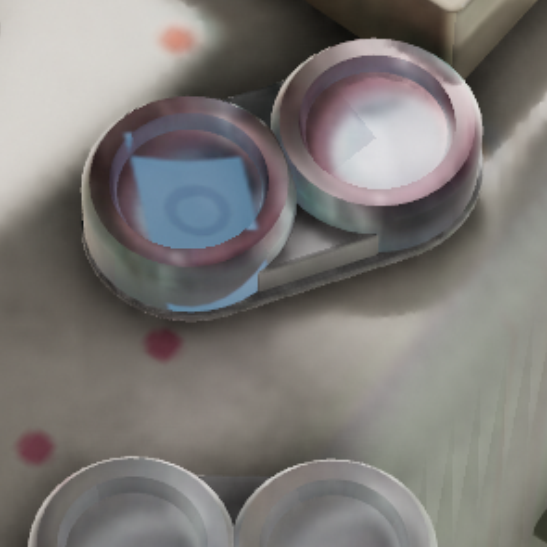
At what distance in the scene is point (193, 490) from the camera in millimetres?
598

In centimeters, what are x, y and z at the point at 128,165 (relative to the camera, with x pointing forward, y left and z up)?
(62.7, 2.1, 1.5)

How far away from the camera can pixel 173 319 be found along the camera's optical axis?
62.6cm

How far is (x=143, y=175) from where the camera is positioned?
0.626m

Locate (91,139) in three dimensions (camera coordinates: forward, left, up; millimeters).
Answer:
(641, 27, 20)

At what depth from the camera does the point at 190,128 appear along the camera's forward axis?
24.79 inches

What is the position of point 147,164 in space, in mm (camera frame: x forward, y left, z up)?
(627, 18, 16)

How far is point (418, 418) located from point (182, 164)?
1.96 inches

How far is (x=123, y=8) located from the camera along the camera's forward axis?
0.653 metres

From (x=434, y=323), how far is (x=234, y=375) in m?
0.030

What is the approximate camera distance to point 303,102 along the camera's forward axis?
0.629 metres

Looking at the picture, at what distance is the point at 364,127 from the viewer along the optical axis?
24.86 inches

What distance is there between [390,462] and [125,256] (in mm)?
48

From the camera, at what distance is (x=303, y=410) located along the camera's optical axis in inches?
24.40

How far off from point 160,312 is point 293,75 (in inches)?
1.56

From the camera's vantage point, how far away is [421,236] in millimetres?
628
